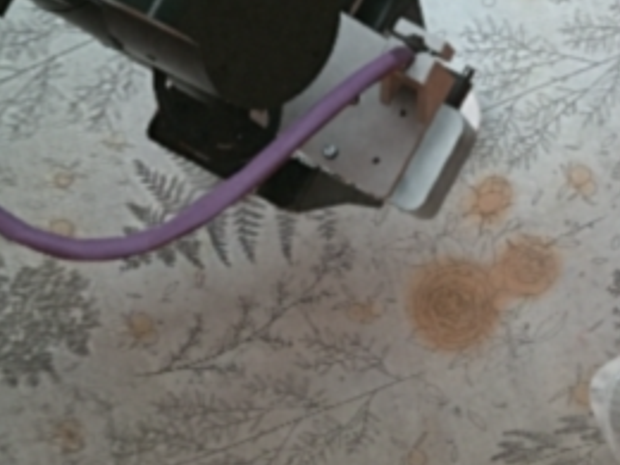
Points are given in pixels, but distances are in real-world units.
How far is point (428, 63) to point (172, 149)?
13.1 centimeters
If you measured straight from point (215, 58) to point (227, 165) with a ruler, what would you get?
12.6 centimeters
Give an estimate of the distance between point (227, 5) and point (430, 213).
14.0 centimeters
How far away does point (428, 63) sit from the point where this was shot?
70.6 centimeters
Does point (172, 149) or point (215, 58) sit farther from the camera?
point (172, 149)
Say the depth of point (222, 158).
71.3 centimeters
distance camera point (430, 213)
74.6 centimeters
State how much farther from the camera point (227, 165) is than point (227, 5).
12.6 centimeters
